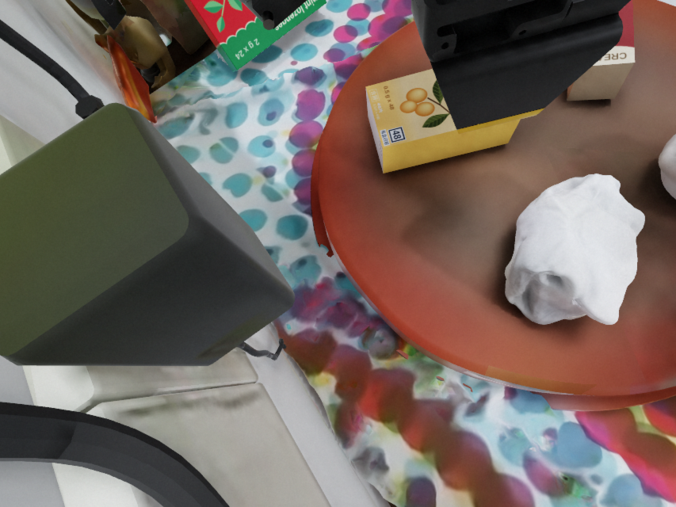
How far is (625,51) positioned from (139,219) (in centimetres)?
28.8

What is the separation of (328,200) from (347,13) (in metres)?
0.228

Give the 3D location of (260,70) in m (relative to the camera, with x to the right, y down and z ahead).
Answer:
(-0.077, -0.181, 0.345)

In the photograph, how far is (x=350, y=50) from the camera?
0.335m

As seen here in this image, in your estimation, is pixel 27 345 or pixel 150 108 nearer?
pixel 27 345

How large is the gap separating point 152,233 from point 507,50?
12.7 cm

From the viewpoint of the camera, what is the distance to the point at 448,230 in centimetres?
23.2

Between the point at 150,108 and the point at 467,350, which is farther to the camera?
the point at 150,108

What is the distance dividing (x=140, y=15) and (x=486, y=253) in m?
0.454

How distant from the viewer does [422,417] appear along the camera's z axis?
0.768 feet

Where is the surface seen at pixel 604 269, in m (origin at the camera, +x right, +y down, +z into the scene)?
(0.125, 0.008, 0.170)

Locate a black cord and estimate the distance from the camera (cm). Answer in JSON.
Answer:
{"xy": [105, 453], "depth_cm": 4.5}

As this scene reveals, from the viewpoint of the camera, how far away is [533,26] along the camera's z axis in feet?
0.373

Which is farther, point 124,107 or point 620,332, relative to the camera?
point 620,332

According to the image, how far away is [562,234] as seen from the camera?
0.562ft

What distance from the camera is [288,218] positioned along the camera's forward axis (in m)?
0.290

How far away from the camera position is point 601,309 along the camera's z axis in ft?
0.552

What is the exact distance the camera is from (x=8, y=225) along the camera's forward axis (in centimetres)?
5.1
